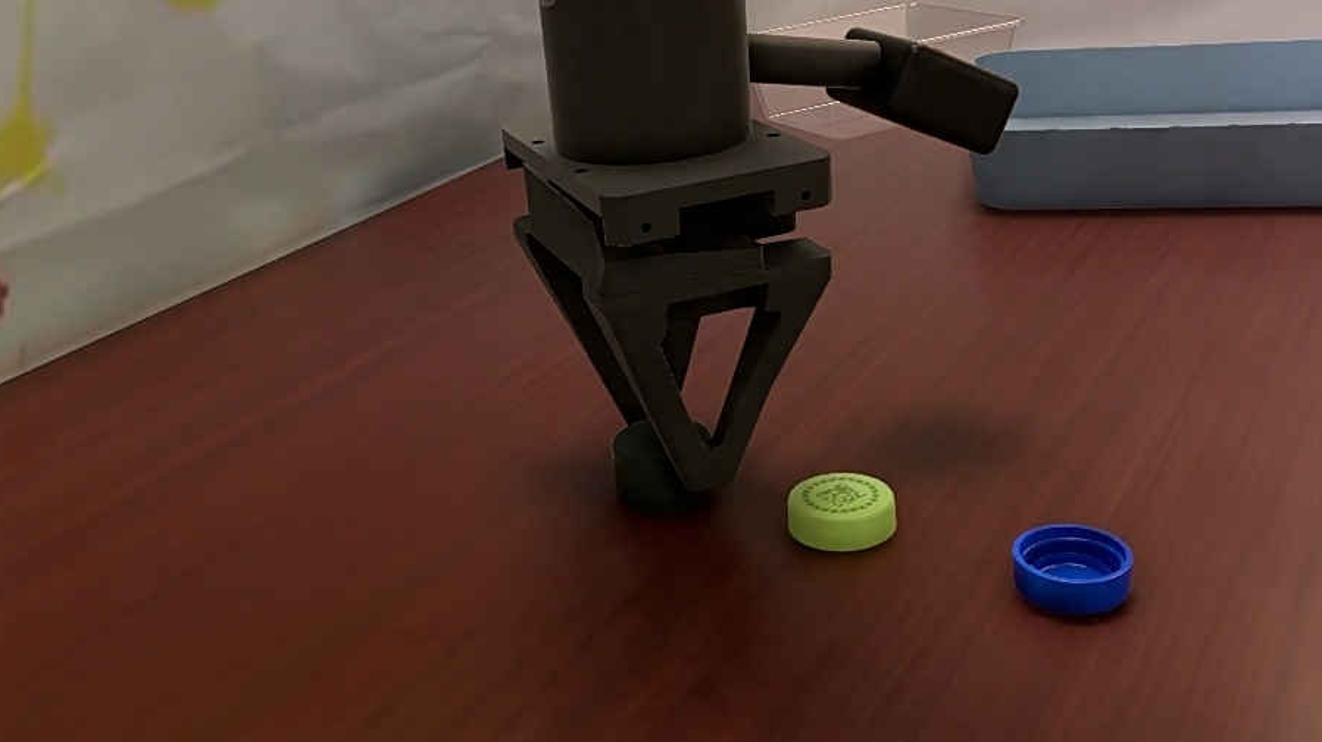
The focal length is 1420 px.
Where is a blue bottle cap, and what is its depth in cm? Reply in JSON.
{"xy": [1080, 584], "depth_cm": 35.9}
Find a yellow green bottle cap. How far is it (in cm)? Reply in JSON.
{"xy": [827, 526], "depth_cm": 40.1}
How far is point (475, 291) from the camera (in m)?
0.637
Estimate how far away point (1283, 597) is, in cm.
36.4
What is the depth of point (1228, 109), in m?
0.784
